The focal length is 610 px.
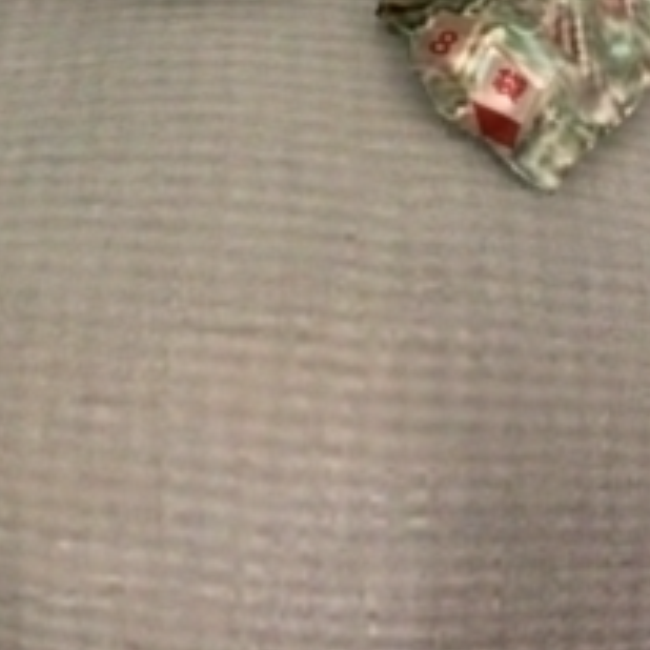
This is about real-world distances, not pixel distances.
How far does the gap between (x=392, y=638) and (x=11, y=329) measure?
148 mm

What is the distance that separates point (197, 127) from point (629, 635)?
21.3 centimetres

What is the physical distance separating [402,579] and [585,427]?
0.072 meters

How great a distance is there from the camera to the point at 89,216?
0.592 ft

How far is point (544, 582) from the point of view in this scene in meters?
0.159

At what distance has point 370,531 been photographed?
16.1 cm

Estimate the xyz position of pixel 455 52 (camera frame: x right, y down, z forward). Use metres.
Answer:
(0.042, -0.090, 0.183)

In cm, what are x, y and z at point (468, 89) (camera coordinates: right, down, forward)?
(4.6, -7.8, 18.5)

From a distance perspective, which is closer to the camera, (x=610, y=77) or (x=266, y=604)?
(x=266, y=604)

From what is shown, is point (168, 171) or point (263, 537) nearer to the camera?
point (263, 537)

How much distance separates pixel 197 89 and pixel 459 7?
92 millimetres

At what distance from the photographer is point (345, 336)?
174 millimetres

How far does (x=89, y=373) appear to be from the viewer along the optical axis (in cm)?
16.8

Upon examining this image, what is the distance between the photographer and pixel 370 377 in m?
0.171

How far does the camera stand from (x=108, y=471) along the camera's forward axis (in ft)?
0.531

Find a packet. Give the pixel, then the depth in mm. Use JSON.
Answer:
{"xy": [493, 39], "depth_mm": 177}

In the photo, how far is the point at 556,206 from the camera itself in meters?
0.187
